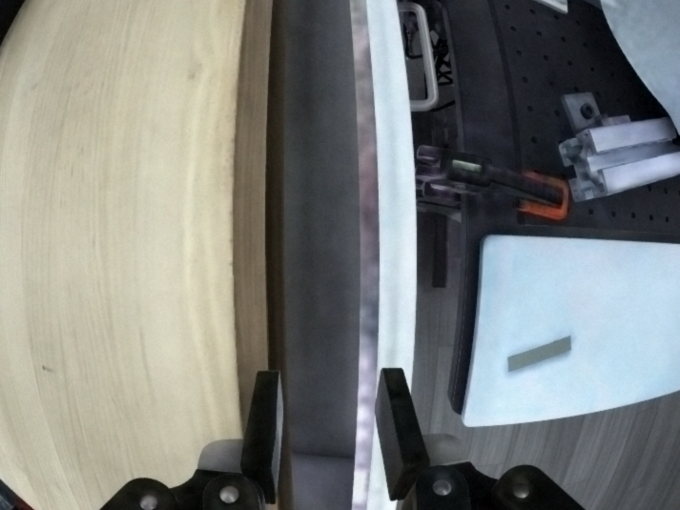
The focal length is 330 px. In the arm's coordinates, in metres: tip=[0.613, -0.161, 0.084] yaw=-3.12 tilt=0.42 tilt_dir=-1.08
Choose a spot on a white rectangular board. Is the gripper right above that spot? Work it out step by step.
White rectangular board: pixel (615, 295)
Where the gripper would land: (361, 304)
Offset right in the image ≈ 0.217 m
Offset up in the image ≈ 0.008 m
Image right, in the arm's axes = (cos(yaw), sin(yaw)) = (cos(-3.12), sin(-3.12)) = (-1.000, -0.022)
Image up, in the arm's axes = (-sin(yaw), cos(yaw)) = (0.022, -1.000)
Move = offset right × image right + offset up × image up = 0.217 × (-1.000, -0.022) + 0.008 × (0.022, -1.000) = (-0.217, -0.013) m
Target = tip + move = (0.613, -0.161) + (-0.217, -0.013) = (0.396, -0.174) m
Distance to move = √((-0.217)² + (-0.013)²) = 0.217 m
Lined up (within 0.02 m)? 0.217 ≥ 0.02, so no
